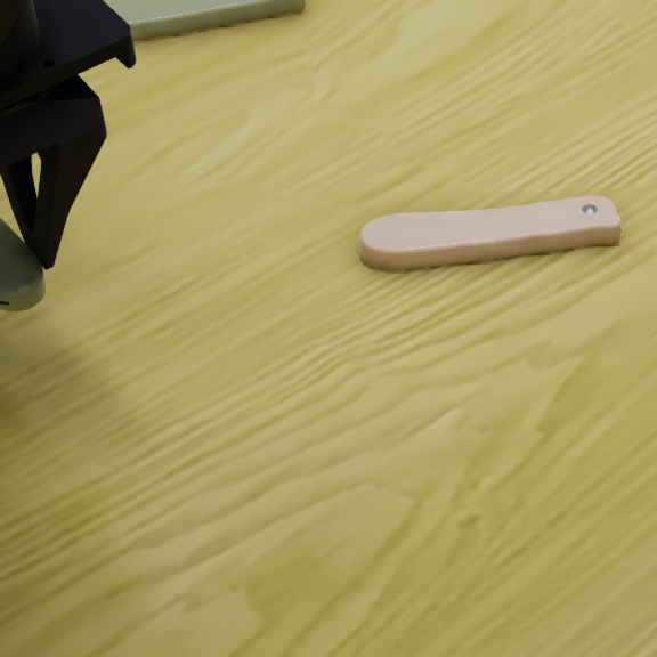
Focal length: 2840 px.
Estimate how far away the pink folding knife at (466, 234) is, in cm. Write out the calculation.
Physical size ≈ 10.1 cm
Edges: (360, 244), (621, 220)
Size in pixels = √((621 − 360)² + (244 − 220)²) = 262 px
Distance = focal length × physical size / size in pixels = 2840 × 10.1 / 262 = 109.5 cm
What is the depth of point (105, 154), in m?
1.141
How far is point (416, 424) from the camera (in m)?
1.028
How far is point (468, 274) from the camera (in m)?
1.090
